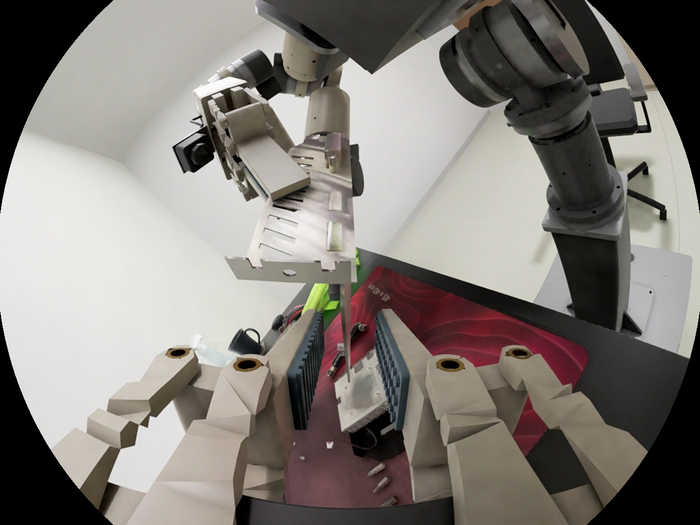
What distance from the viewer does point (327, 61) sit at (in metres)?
0.324

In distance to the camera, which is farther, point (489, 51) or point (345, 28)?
point (345, 28)

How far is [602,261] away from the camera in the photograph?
22.3cm

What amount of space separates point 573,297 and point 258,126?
1.906 feet

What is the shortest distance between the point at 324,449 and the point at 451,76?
0.513m

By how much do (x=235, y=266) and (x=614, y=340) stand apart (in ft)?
0.850

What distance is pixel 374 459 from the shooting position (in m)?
0.205

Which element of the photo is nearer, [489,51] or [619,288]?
[489,51]

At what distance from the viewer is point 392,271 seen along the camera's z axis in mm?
463

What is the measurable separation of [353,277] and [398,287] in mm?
341

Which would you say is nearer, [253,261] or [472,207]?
[253,261]

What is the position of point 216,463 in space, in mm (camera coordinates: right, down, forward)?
(-15, 23, 18)

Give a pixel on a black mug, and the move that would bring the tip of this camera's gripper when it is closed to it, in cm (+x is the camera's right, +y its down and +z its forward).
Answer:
(241, 346), offset (-36.3, 25.2, 62.3)

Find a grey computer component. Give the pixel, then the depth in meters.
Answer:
[336, 248], 0.090 meters

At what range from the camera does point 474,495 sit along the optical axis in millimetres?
14

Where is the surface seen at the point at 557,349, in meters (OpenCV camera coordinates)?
(0.178, 0.074, 0.146)

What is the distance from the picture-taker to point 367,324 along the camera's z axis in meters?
0.411

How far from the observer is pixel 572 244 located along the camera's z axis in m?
0.263

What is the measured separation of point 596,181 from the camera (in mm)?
176
